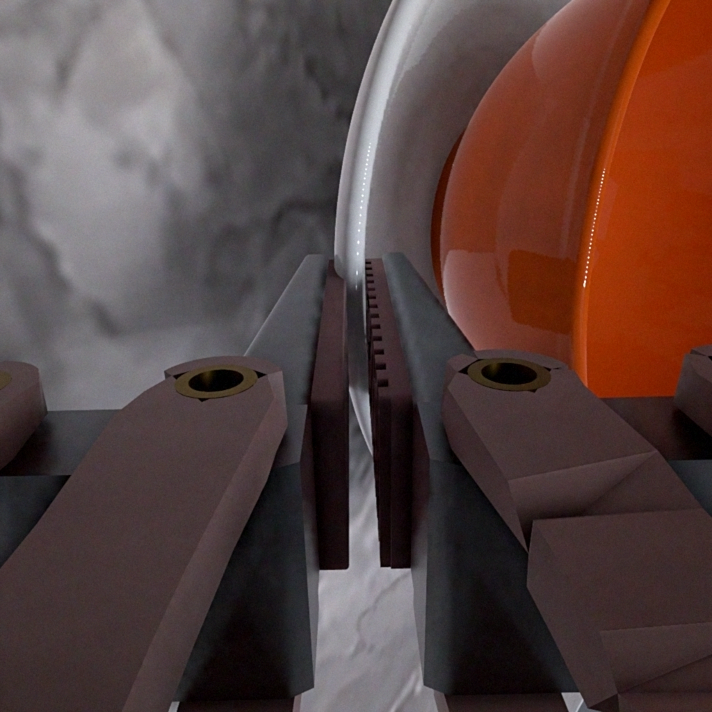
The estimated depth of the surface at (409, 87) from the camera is 11.9 cm.
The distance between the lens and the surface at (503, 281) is 10.2 cm.
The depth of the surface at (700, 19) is 13.7 cm.
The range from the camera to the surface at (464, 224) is 11.3 cm.
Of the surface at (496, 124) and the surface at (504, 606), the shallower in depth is the surface at (504, 606).
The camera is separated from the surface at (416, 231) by 13.9 cm.
